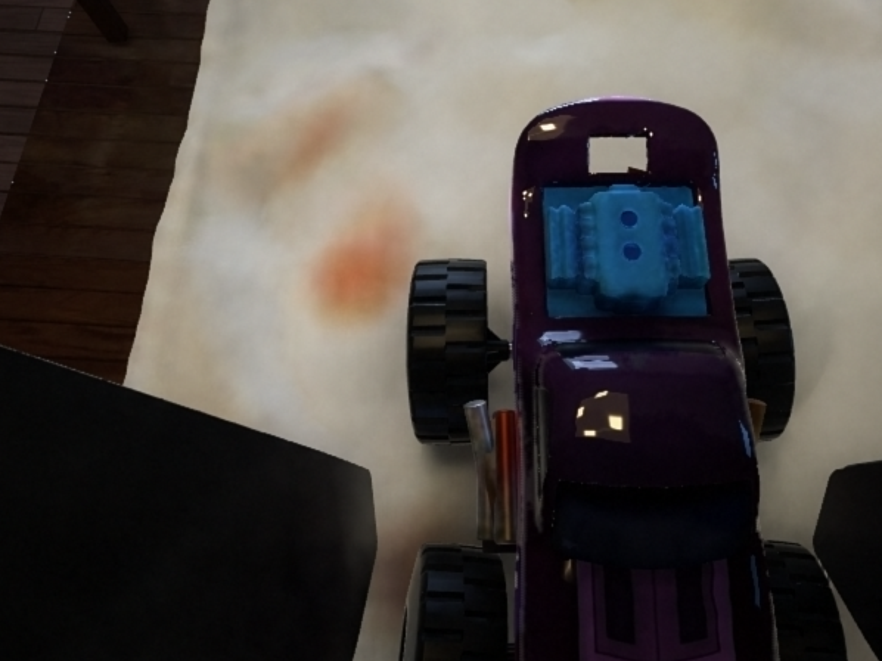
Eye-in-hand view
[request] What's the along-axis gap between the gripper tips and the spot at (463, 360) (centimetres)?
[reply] Approx. 1.5 centimetres
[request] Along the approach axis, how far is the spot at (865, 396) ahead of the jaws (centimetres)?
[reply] Approx. 3.6 centimetres
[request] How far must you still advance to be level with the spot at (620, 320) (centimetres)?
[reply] Approx. 0.5 centimetres
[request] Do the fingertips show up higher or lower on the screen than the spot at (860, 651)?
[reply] Higher
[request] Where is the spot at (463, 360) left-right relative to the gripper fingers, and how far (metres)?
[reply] Left by 0.016 metres
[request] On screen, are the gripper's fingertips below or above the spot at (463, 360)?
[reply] Below
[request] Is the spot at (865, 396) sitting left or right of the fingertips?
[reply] Right
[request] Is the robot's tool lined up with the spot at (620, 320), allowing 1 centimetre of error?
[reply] No
